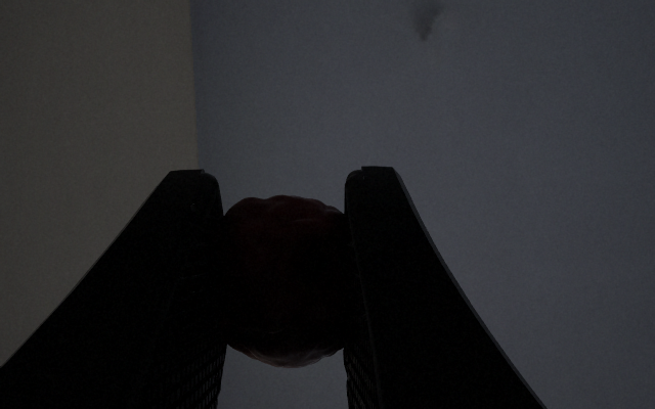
Am I right that the point at (187, 139) is closer to the camera than the point at (310, 292), or not?
nope
Depth-wise, which is further back, the point at (62, 92) or the point at (254, 231)?
the point at (62, 92)
the depth at the point at (362, 354)?
6.2 cm
Please report the distance between the lens and the point at (211, 303).
7.6 cm
is the point at (78, 242) further away than 11 cm from cam
yep
How far is the point at (362, 354) away from the point at (310, 292)?
1.4 cm
What's the straight distance from the point at (78, 242) over to the point at (187, 139)?
10.3 cm
How far off is the point at (62, 92) from the point at (254, 231)?
17.6 cm
